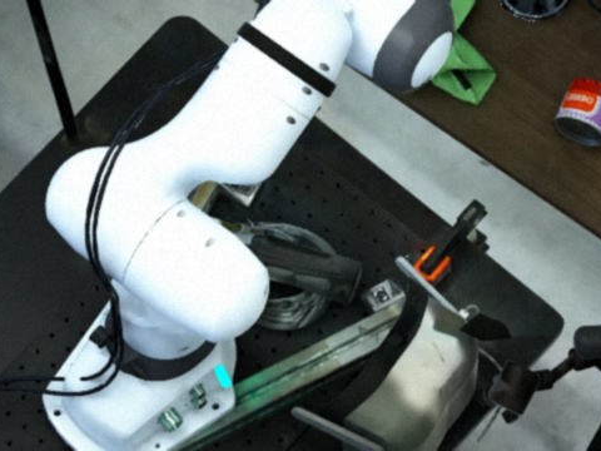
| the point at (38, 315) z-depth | 3.71 meters |
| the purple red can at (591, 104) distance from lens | 3.79 meters |
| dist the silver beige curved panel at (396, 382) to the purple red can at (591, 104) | 0.48 meters |
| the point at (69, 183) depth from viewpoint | 3.30 meters |
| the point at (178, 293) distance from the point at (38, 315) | 0.48 meters |
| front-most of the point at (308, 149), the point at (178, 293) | the point at (178, 293) |
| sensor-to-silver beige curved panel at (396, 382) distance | 3.51 meters |
